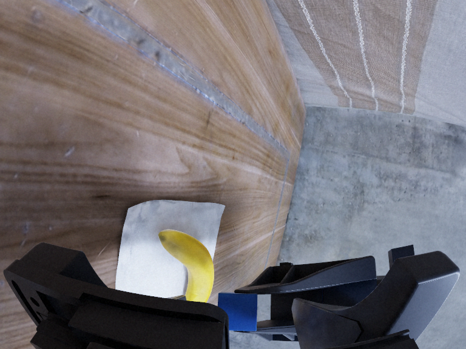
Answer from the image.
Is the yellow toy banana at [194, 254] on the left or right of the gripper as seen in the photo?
left

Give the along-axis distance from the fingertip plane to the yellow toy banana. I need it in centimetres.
9.7

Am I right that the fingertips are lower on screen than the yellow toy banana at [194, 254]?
yes

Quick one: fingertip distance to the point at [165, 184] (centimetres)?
14.4

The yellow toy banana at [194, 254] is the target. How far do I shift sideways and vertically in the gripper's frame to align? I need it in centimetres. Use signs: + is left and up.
+5.2, -3.4

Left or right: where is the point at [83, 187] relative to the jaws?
left

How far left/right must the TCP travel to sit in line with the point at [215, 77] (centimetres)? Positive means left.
+3.7

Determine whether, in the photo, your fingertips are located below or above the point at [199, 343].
above

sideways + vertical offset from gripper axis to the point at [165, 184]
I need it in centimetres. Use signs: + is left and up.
+8.1, +4.4

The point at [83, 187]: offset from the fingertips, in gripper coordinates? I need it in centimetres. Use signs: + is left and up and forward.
+11.7, +7.3, +2.5

